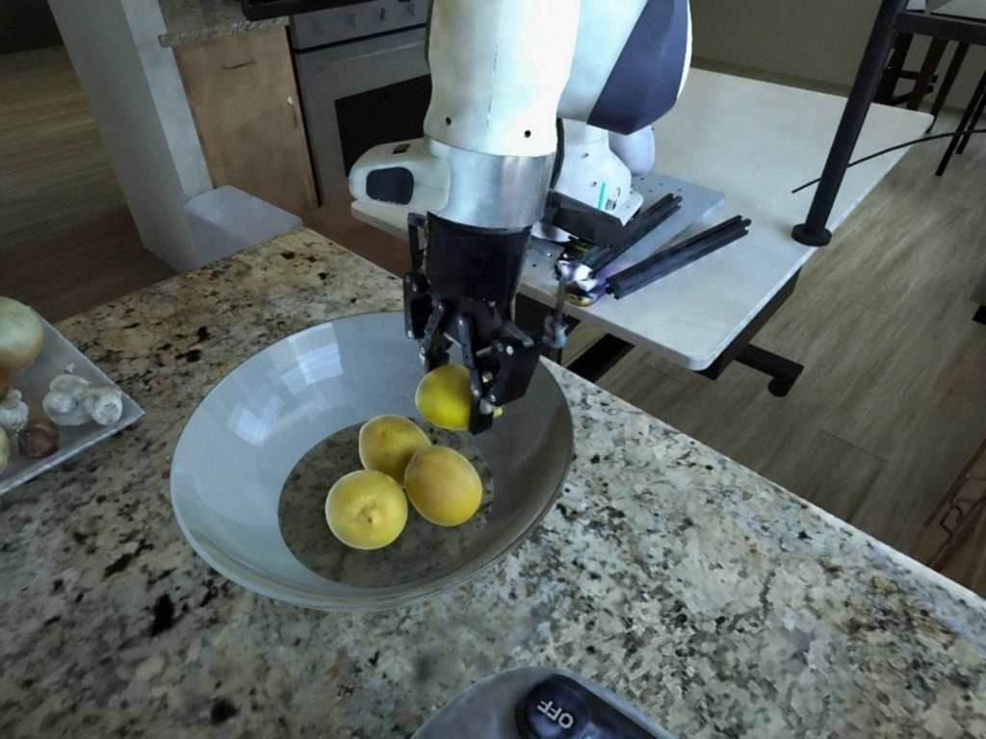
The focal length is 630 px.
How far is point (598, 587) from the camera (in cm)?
48.4
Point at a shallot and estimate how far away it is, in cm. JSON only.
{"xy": [38, 433], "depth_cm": 54.4}
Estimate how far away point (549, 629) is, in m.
0.458
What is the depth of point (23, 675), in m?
0.431
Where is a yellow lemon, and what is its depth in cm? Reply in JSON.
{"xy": [449, 381], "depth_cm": 50.3}
